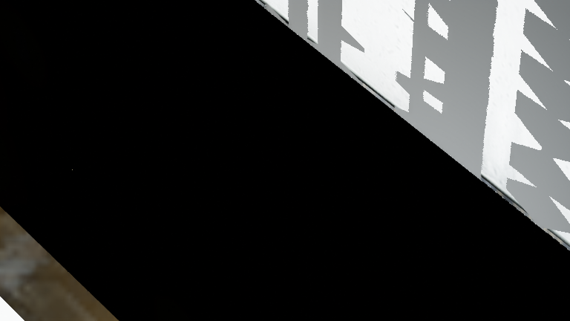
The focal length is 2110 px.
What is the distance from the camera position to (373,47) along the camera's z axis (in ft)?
6.178

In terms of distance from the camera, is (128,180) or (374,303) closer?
(374,303)

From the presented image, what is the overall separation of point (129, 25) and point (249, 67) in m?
0.281

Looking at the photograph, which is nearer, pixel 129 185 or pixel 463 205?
pixel 463 205

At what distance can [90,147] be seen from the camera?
2593mm

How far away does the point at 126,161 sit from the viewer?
2527 mm

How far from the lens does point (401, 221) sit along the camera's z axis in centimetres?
204.5

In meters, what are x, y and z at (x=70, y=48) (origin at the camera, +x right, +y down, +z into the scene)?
(-0.253, -0.132, 2.488)

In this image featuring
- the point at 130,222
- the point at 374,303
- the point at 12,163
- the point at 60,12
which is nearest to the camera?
the point at 374,303

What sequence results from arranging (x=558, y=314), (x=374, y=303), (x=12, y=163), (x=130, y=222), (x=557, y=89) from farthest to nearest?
(x=12, y=163) → (x=130, y=222) → (x=374, y=303) → (x=558, y=314) → (x=557, y=89)

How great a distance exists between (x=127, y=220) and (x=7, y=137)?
271 millimetres

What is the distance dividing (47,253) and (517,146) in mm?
1382

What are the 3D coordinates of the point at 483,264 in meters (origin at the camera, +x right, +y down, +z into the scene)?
(0.181, 0.095, 1.926)

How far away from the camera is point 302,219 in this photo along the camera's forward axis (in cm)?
220.9

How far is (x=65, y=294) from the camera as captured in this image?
9.790 ft

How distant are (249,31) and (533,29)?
45.0cm

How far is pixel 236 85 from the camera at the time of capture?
2.172 meters

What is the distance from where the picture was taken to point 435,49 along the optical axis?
1.794 m

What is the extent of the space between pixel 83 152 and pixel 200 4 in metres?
0.557

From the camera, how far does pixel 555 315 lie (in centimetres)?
187.3

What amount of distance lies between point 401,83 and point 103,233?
0.916m

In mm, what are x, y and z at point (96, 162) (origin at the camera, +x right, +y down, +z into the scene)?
(-233, 2, 2602)

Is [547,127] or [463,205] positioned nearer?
[547,127]
